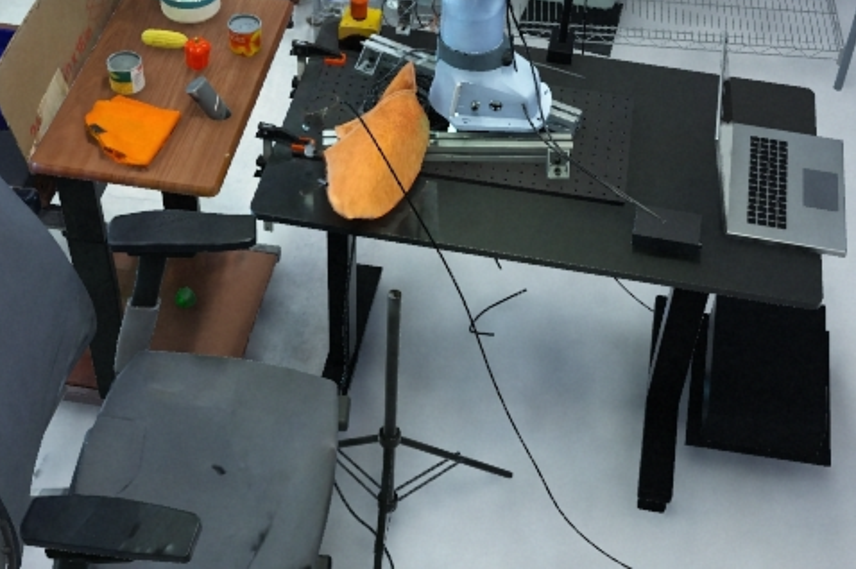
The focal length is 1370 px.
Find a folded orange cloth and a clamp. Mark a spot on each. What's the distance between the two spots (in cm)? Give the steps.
Folded orange cloth: at (122, 142), depth ≈ 246.1 cm
Clamp: at (299, 49), depth ≈ 265.9 cm
Difference in the image plane ≈ 35.8 cm
Depth difference = 265.9 − 246.1 = 19.8 cm
Straight-line distance = √(difference in the image plane² + depth difference²) = √(35.8² + 19.8²) = 40.9 cm
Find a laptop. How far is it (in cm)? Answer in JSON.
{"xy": [797, 167], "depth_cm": 250.9}
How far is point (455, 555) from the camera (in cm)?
275.5
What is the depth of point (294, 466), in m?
2.282
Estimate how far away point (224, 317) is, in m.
3.126
